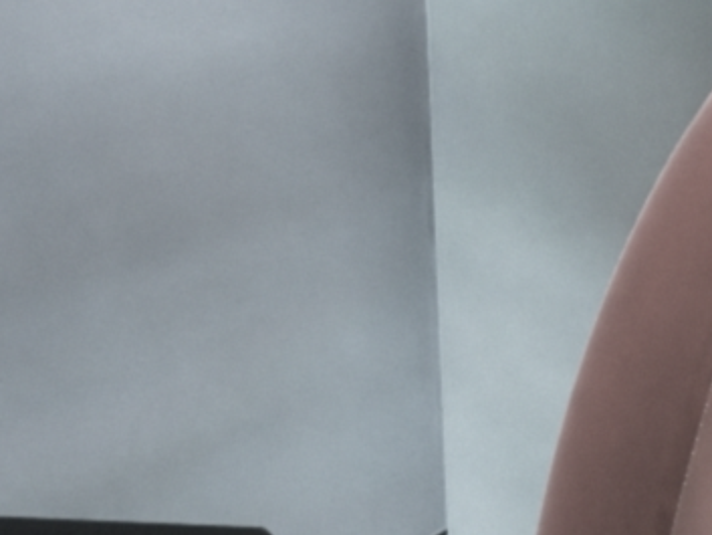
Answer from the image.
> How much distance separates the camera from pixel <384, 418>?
0.462 m
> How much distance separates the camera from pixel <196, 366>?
0.392 m
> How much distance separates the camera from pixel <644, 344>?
0.099 m
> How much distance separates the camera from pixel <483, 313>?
0.424 m
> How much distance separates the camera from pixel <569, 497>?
0.104 m
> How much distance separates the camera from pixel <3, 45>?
0.314 m
